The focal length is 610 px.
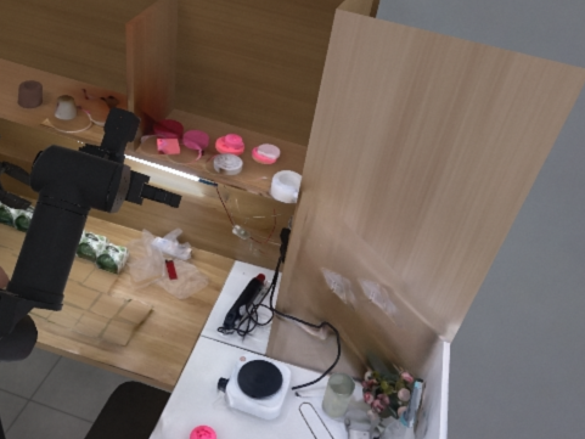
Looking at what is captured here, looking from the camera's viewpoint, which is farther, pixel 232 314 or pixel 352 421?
pixel 232 314

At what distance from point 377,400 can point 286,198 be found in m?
0.50

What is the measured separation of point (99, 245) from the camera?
170.0 cm

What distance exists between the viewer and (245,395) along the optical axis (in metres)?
1.40

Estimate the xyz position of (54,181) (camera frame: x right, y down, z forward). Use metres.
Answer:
(-0.340, -0.054, 0.865)

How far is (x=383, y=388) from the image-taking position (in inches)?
55.52

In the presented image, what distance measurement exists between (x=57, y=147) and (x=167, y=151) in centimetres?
50.7

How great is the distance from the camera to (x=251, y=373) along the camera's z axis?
4.715ft

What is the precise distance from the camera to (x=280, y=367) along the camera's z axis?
1.48 m

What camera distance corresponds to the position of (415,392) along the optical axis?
1.30 m

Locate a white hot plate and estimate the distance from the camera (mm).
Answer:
[254,388], 1408 mm

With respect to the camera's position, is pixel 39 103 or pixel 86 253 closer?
pixel 39 103

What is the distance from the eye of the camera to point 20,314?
0.80 meters

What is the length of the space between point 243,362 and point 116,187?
2.371ft

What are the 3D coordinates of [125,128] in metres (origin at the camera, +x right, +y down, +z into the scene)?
(-0.284, -0.156, 1.038)

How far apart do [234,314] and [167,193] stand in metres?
0.56

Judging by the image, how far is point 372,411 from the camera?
55.10 inches

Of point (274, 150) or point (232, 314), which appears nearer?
point (274, 150)
